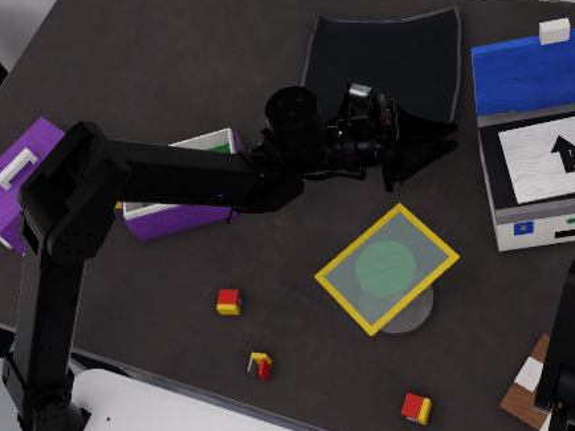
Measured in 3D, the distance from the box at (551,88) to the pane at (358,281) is 13 inches.
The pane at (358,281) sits 37 inches from the camera.
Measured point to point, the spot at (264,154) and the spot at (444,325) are 12 inches apart.
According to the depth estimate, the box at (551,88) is 38 inches from the camera.
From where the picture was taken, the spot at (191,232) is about 46 inches away.
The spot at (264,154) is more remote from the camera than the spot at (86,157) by 6 inches.
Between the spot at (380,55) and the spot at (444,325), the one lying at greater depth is the spot at (380,55).
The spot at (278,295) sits 43 inches from the camera.
